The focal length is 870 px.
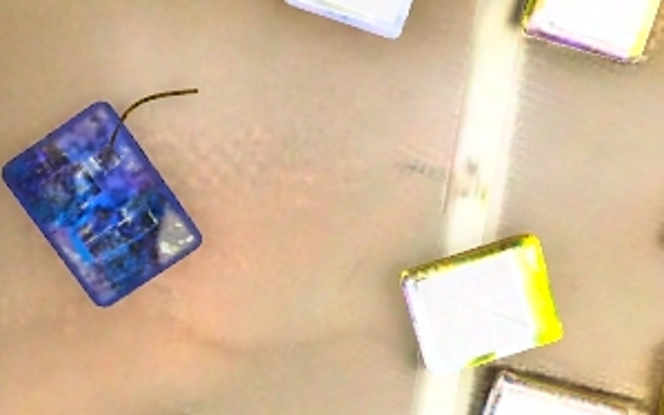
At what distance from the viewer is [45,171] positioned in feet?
0.621

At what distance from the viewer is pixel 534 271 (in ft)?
0.675

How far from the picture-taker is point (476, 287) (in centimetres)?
20.5

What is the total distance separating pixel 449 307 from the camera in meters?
0.205

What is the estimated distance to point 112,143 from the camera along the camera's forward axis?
189 millimetres

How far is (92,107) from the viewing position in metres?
0.188

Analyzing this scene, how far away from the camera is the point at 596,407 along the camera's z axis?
0.705ft

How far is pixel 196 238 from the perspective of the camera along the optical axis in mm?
197
